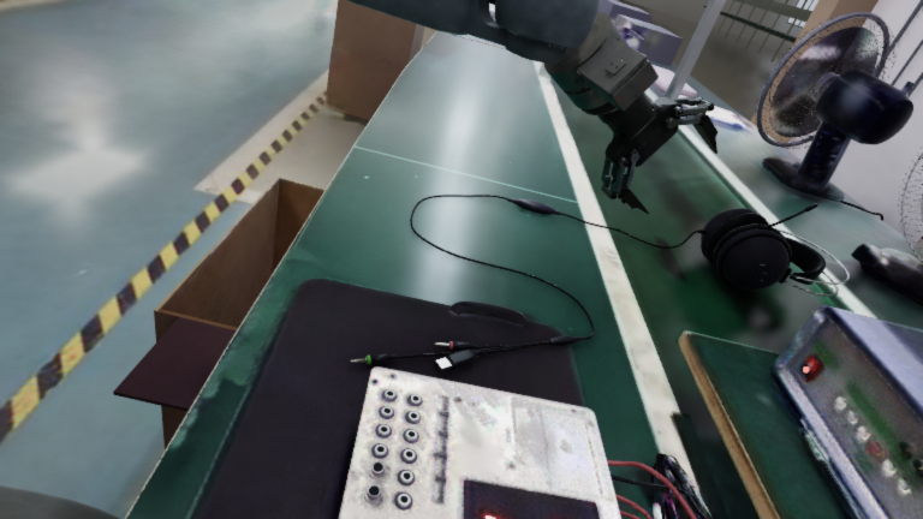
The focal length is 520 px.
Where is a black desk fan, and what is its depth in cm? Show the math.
Pixel: (864, 103)
Endpoints: (782, 59), (882, 142)
Apparent span = √((882 − 782)² + (142 − 59)²) = 130 px
Real span ≈ 29.1 cm
Distance from the camera = focal length × real span ÷ apparent span = 520 × 29.1 ÷ 130 = 116.4 cm
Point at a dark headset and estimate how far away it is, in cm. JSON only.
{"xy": [758, 252], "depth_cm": 75.1}
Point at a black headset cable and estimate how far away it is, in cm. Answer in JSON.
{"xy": [453, 363], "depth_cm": 48.7}
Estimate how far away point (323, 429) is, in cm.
40.2
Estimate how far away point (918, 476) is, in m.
0.35
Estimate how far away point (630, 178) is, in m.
0.60
